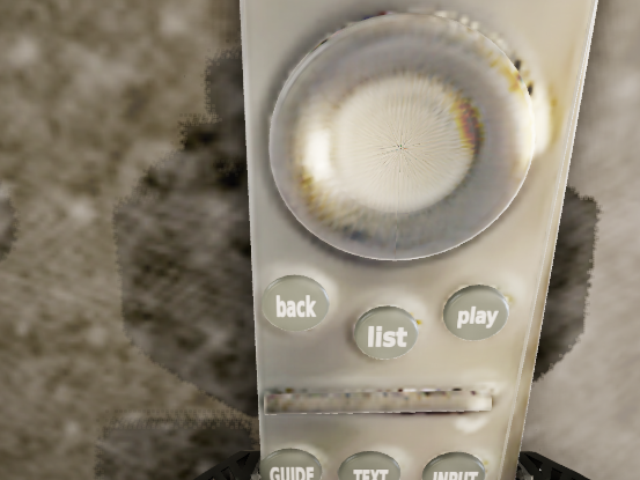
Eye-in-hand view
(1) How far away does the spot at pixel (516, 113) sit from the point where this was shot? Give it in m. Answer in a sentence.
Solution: From the viewpoint of this photo, the spot at pixel (516, 113) is 0.075 meters away.
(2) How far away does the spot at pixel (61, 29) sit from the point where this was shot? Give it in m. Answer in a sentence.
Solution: From the viewpoint of this photo, the spot at pixel (61, 29) is 0.084 meters away.
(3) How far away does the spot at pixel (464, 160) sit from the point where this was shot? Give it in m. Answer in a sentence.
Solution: From the viewpoint of this photo, the spot at pixel (464, 160) is 0.078 meters away.
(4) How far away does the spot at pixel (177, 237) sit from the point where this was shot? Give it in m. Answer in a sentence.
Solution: From the viewpoint of this photo, the spot at pixel (177, 237) is 0.098 meters away.
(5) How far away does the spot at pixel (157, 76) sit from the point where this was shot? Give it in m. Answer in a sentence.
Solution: From the viewpoint of this photo, the spot at pixel (157, 76) is 0.087 meters away.
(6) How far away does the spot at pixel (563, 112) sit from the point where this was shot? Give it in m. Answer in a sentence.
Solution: From the viewpoint of this photo, the spot at pixel (563, 112) is 0.076 meters away.
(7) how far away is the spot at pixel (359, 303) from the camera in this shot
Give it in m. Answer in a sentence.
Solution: The camera is separated from the spot at pixel (359, 303) by 0.087 meters.
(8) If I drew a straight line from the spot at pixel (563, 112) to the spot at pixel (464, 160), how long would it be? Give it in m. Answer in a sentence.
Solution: The distance from the spot at pixel (563, 112) to the spot at pixel (464, 160) is 0.011 meters.
